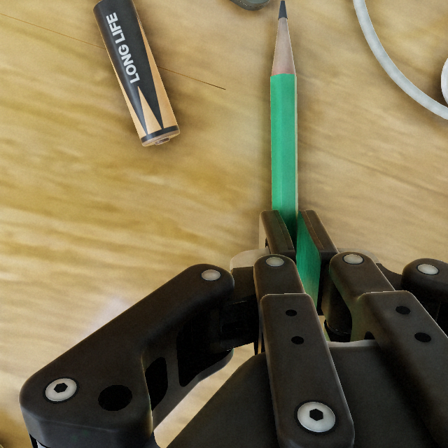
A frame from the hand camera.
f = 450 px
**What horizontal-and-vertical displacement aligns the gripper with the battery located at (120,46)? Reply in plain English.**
Needs 5.7 centimetres to the left and 6.6 centimetres up to point at the battery located at (120,46).

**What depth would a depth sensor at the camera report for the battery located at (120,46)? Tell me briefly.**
Depth: 14.9 centimetres.

